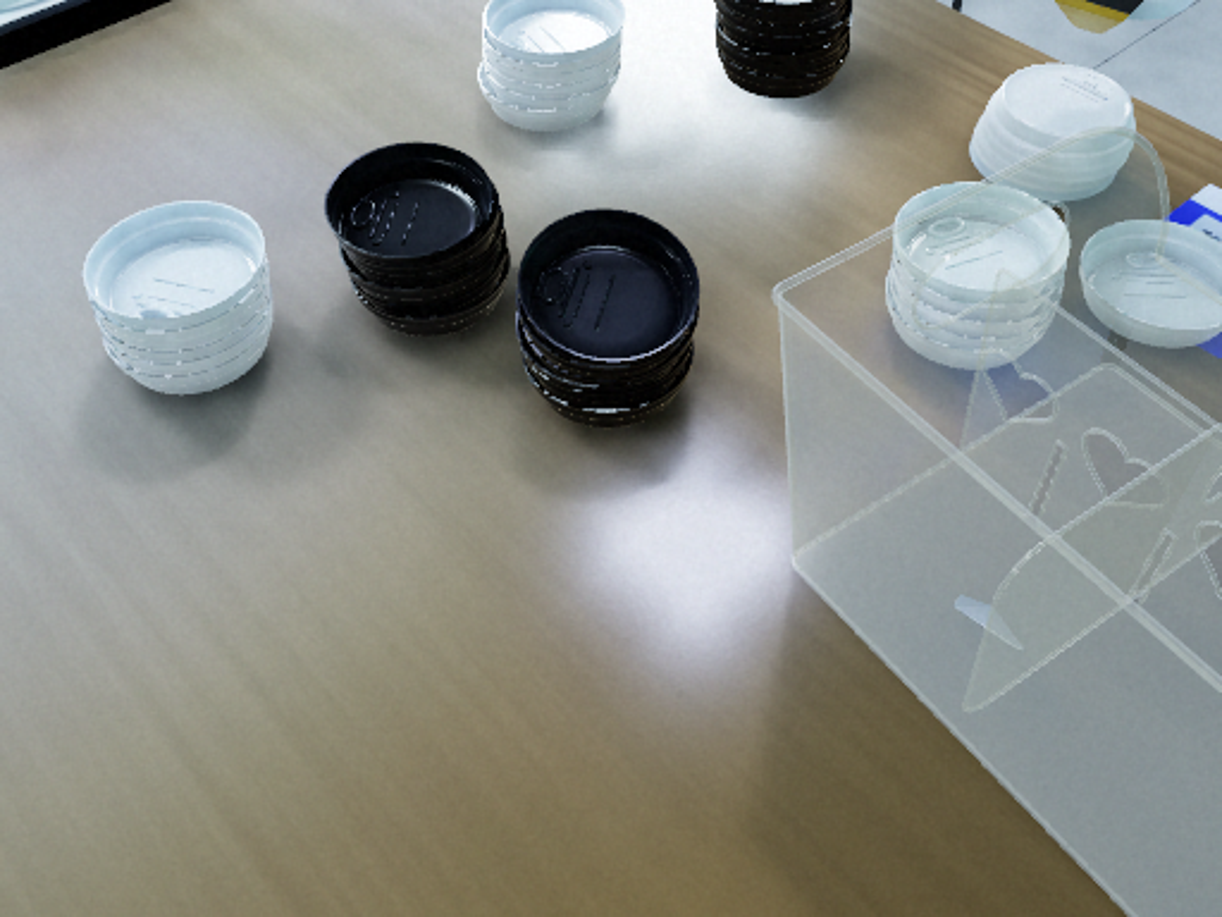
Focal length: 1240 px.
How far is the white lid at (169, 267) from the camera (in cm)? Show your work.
Actual span ~ 8.2 cm
Endpoints: (90, 294), (262, 236)
Apparent span = sqrt((262 - 90)**2 + (294 - 236)**2) = 182 px
Depth = focal length * actual span / apparent span = 1240 * 8.2 / 182 = 55.9 cm
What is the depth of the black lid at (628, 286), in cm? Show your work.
Actual span ~ 8.3 cm
Endpoints: (518, 286), (699, 286)
Apparent span = 699 - 518 = 181 px
Depth = focal length * actual span / apparent span = 1240 * 8.3 / 181 = 56.9 cm
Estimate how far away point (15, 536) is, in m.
0.551
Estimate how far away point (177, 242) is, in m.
0.612
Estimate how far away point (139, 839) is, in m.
0.460
